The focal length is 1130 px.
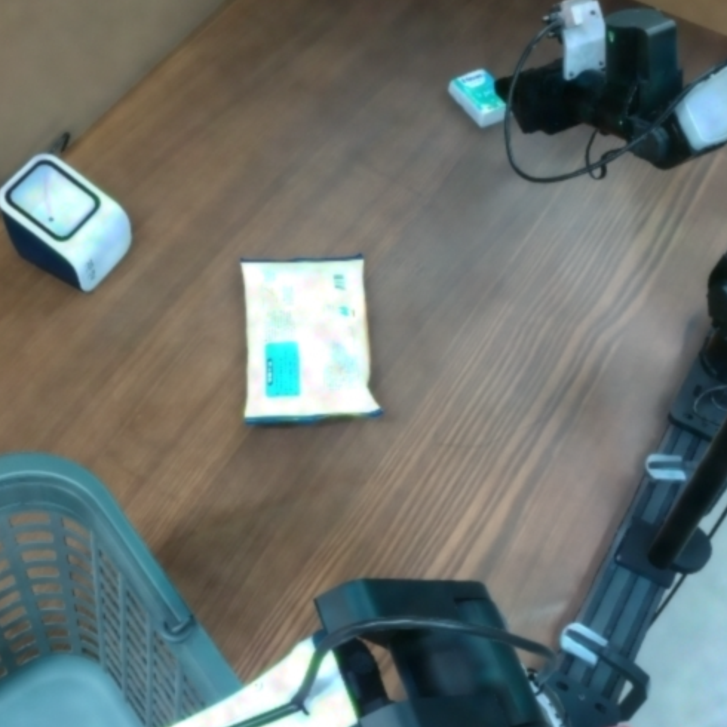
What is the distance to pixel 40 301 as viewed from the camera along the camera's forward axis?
3.877 ft

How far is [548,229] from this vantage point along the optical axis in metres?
1.305

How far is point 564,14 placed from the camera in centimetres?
117.0

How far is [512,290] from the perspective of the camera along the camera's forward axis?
49.07 inches

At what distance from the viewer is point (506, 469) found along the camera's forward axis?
1.111 m

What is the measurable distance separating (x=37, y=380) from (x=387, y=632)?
0.648 metres

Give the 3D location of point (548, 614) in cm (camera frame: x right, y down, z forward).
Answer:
(16.6, 22.7, 102.5)

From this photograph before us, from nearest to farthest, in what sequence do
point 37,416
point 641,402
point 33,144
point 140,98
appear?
point 37,416 → point 641,402 → point 33,144 → point 140,98

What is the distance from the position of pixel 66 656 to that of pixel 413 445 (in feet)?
1.263

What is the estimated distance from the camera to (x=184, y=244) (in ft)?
4.084

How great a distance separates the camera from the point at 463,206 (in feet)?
4.311

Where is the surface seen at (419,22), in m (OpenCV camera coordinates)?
(0.074, -0.451, 1.504)

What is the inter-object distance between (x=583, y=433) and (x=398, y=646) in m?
0.599

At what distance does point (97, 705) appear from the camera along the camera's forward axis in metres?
0.917

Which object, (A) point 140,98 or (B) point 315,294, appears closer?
(B) point 315,294

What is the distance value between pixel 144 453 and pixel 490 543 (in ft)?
1.114

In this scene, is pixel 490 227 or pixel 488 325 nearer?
pixel 488 325
